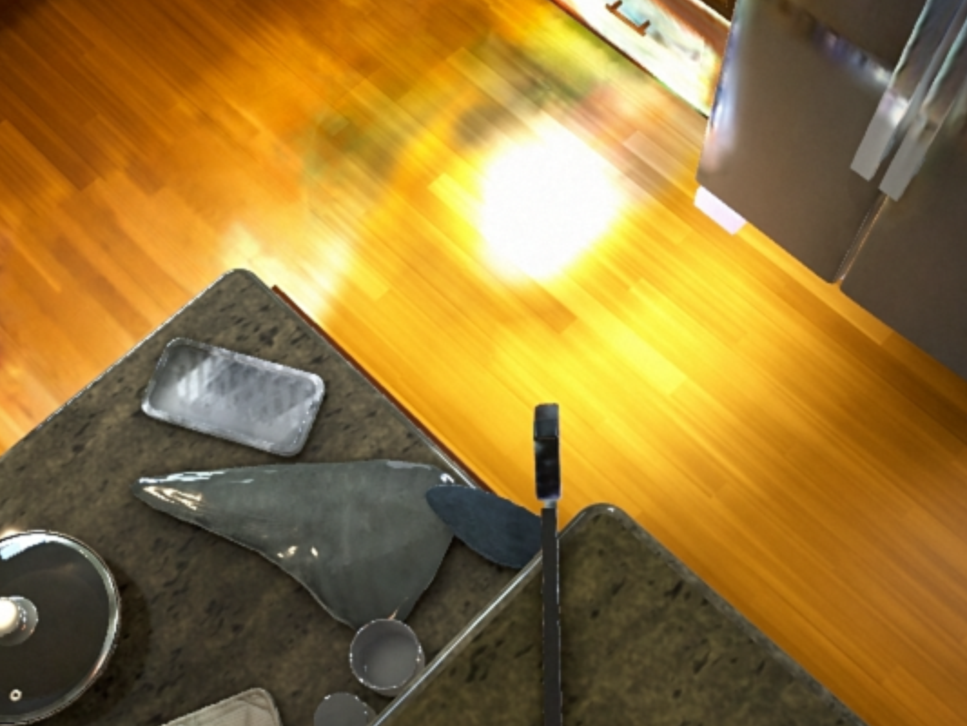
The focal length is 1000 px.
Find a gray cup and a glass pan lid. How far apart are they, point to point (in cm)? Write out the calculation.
Gray cup: at (383, 661), depth ≈ 103.5 cm
Glass pan lid: at (6, 634), depth ≈ 97.5 cm
Difference in the image plane ≈ 36.3 cm
Depth difference = 103.5 - 97.5 = 6.0 cm
Straight-line distance = sqrt(difference in the image plane^2 + depth difference^2) = sqrt(36.3^2 + 6.0^2) = 36.8 cm
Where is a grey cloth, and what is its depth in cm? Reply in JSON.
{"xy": [322, 518], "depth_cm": 106.4}
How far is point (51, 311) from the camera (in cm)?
224.3
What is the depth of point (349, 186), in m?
2.324
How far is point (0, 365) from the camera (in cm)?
220.2
